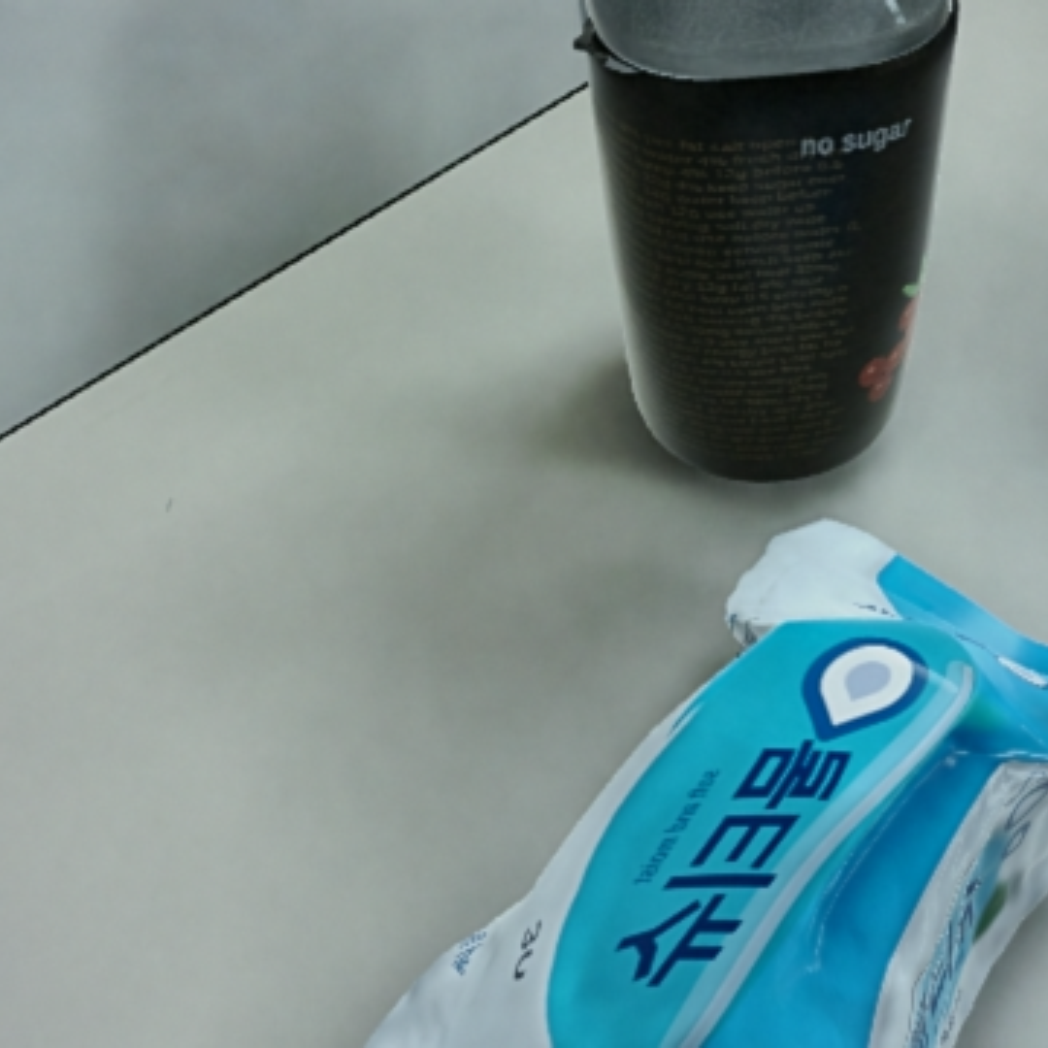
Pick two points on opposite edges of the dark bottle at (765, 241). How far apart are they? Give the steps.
True size ≈ 6.2 cm
Edge pixels: (608, 241), (931, 241)
Size in pixels = 931 − 608 = 323 px
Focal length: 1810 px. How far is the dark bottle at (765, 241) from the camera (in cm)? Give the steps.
Depth = focal length × true size / size in pixels = 1810 × 6.2 / 323 = 34.7 cm
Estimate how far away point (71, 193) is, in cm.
38.1
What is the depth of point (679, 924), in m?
0.283
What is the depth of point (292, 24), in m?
0.395
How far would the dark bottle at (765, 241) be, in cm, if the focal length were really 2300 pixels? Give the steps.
Depth = focal length × true size / size in pixels = 2300 × 6.2 / 323 = 44.1 cm
